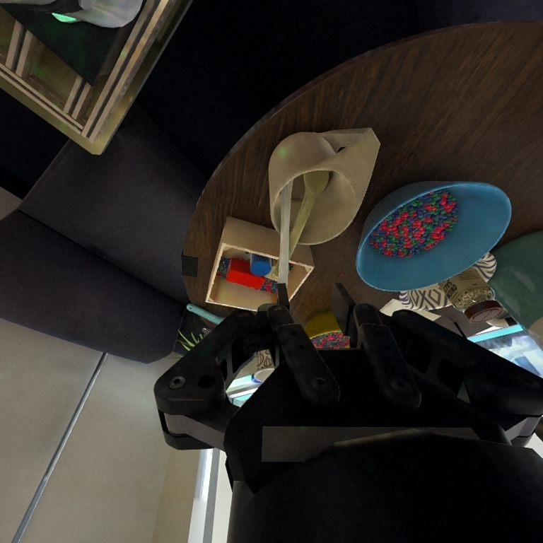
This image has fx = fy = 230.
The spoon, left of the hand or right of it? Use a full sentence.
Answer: To line up with the spoon, the gripper must shift right.
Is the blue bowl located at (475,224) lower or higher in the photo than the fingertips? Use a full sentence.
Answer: The blue bowl located at (475,224) is higher in the photo.
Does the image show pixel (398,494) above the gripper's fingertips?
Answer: No.
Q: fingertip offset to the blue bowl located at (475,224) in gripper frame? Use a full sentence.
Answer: The TCP reaches the blue bowl located at (475,224) after a tool-frame translation of 24 cm to the right, 3 cm up and 15 cm forward.
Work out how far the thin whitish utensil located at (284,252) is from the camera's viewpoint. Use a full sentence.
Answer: The thin whitish utensil located at (284,252) sits 21 cm from the camera.
